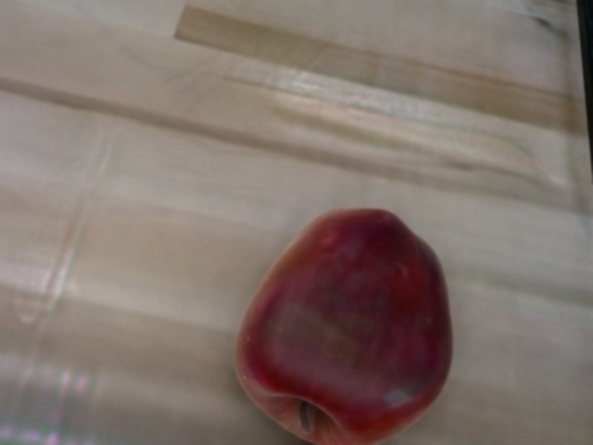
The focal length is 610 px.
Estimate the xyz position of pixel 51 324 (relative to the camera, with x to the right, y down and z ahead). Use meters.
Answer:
(-0.085, 0.035, 0.210)

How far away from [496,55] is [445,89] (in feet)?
0.132

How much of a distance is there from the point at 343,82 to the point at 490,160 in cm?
7.7

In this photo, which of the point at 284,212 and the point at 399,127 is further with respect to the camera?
the point at 399,127

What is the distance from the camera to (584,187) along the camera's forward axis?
0.277 meters

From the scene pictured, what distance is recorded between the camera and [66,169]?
0.240 metres

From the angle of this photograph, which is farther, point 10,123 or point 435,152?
point 435,152

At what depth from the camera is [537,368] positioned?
0.231m

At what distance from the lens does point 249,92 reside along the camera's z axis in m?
0.272

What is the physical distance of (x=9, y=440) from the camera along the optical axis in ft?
0.628

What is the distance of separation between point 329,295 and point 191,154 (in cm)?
11.0

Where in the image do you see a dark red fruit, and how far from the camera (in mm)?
[324, 341], 162 mm

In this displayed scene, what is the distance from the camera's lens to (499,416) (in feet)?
0.721

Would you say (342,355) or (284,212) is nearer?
(342,355)

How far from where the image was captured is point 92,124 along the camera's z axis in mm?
251

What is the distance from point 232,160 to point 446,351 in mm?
122

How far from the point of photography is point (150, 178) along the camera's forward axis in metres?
0.244

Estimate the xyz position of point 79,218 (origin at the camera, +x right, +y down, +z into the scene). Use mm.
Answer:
(-82, -2, 231)
